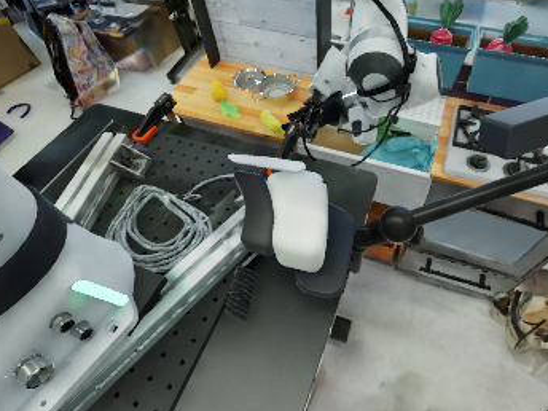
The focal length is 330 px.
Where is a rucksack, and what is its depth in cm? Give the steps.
Location: (83, 75)
Endpoints: (53, 70), (104, 49)
Span in pixels = sqrt((104 - 53)^2 + (70 - 49)^2) = 55 px
True span ≈ 26.1 cm
Distance from the camera = focal length * true span / span in pixels = 330 * 26.1 / 55 = 156.6 cm
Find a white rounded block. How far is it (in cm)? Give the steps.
Location: (297, 203)
Endpoints: (277, 159), (277, 259)
Span in pixels = 259 - 159 = 100 px
True span ≈ 10.7 cm
Distance from the camera = focal length * true span / span in pixels = 330 * 10.7 / 100 = 35.3 cm
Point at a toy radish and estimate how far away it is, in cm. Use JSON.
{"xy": [446, 13], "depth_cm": 73.7}
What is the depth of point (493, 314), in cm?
109.3
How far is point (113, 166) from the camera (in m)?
0.523
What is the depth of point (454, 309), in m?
1.105
